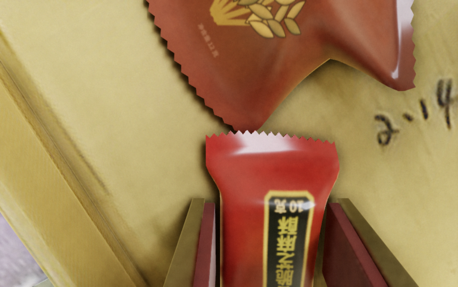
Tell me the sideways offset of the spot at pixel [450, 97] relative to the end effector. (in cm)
Right by 5.3 cm
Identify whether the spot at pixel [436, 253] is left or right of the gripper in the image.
Right
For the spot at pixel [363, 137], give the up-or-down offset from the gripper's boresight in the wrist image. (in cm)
Up by 2.8 cm
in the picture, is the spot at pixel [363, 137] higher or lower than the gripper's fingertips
Higher
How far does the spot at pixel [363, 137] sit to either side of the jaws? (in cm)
Right by 2.8 cm
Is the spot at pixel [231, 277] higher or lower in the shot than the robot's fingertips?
Lower
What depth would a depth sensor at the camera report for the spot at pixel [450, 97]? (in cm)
About 12.0 cm
